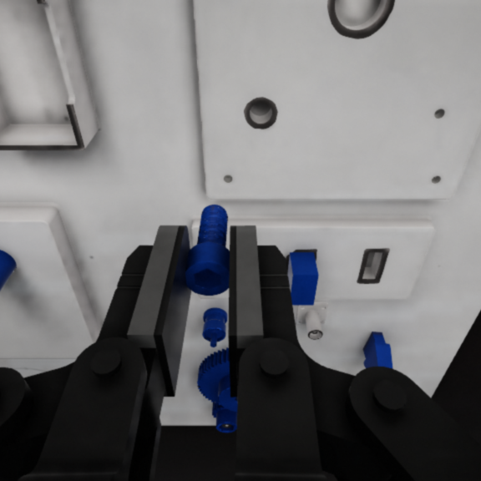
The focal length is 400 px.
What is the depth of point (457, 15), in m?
0.132
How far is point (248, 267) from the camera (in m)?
0.088
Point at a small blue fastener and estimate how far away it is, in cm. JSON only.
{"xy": [214, 260], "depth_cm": 10.0}
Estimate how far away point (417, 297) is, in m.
0.230
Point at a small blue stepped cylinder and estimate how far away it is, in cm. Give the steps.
Pixel: (211, 335)
Opposite edges: (214, 347), (215, 307)
Size in the image = √((215 - 214)² + (347 - 307)²) = 40 px
Physical size ≈ 2.3 cm
Depth = focal length × physical size / size in the image = 400 × 2.3 / 40 = 23.0 cm
